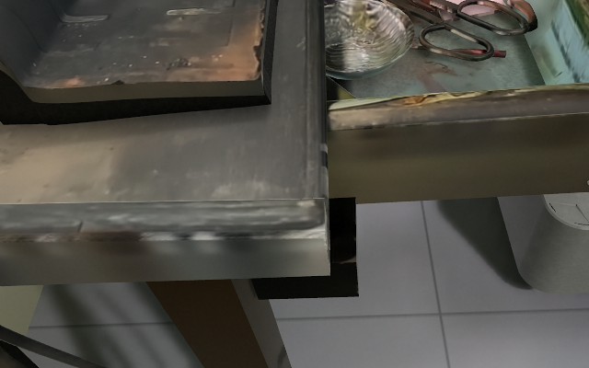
Q: How much farther from the viewer is the spot at pixel 374,15 than the spot at pixel 389,168? In metres, please. Tell me briefly.
A: by 0.117 m
Q: How far from the camera would you say the shears at pixel 438,25 is? In metres, please. Tell me briefly.
A: 0.440 m from the camera.
Q: 0.2 m — is the spot at pixel 148,114 closer than that to the camera?
A: No
Q: what depth is the spot at pixel 549,39 at
In metres, please. Tell me briefly.
A: Roughly 0.412 m from the viewpoint.
Q: camera to the spot at pixel 40,344 longer than camera to the spot at pixel 455,3?
A: No
